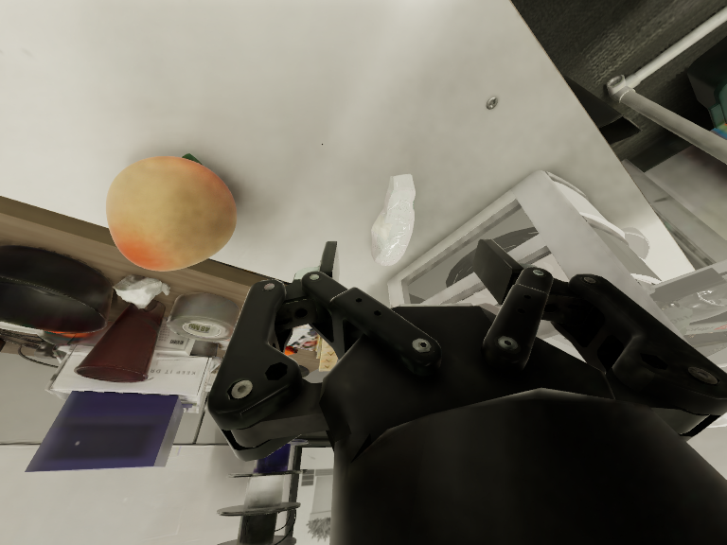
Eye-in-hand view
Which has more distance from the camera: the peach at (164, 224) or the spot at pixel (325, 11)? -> peach at (164, 224)
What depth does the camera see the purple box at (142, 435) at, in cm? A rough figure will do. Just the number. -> 43
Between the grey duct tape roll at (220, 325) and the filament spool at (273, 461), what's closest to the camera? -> grey duct tape roll
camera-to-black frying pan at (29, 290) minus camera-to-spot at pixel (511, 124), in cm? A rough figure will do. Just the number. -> 24
